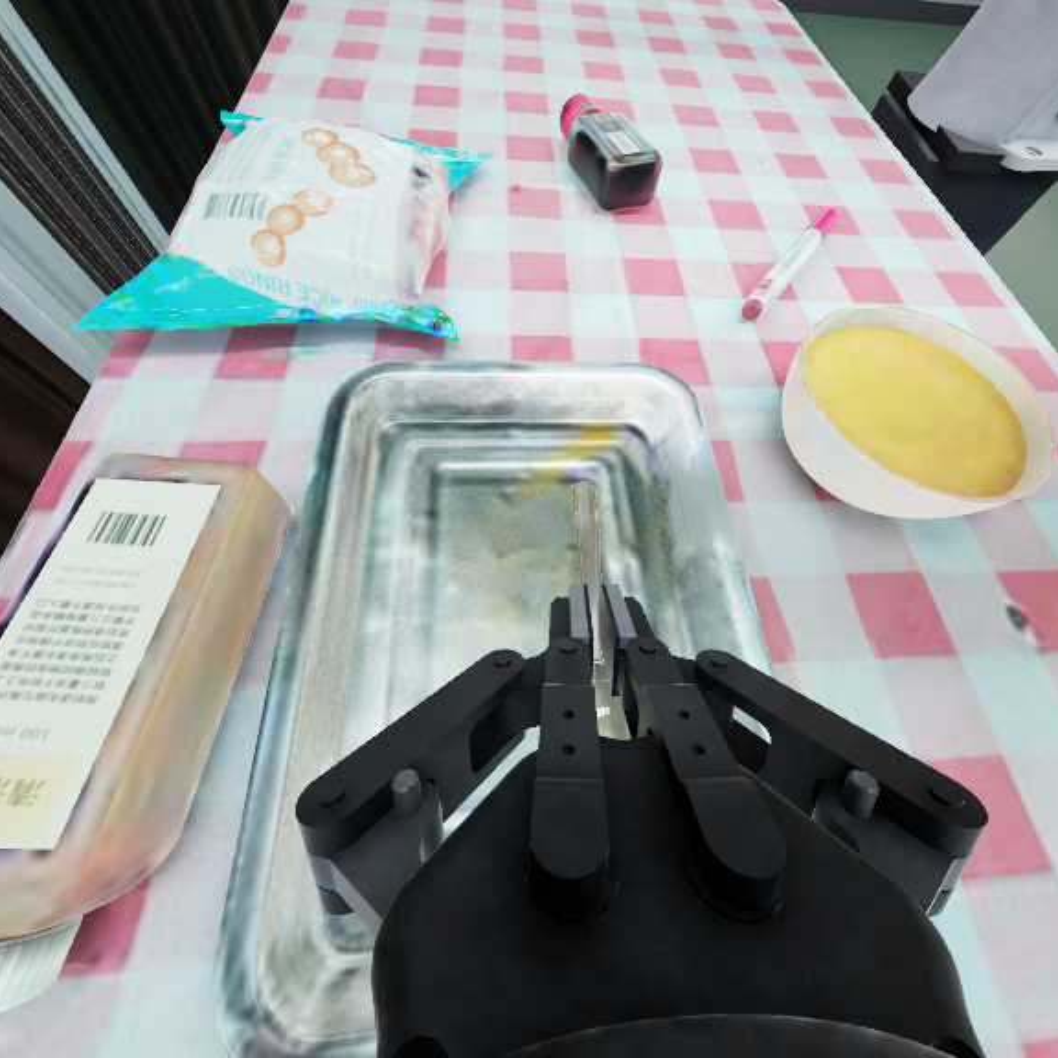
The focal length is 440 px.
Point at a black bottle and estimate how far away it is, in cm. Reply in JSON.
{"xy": [597, 160], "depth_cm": 31.1}
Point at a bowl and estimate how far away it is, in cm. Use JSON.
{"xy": [864, 425], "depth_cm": 20.2}
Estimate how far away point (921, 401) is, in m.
0.212
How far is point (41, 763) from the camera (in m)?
0.122
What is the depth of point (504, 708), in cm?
11.5
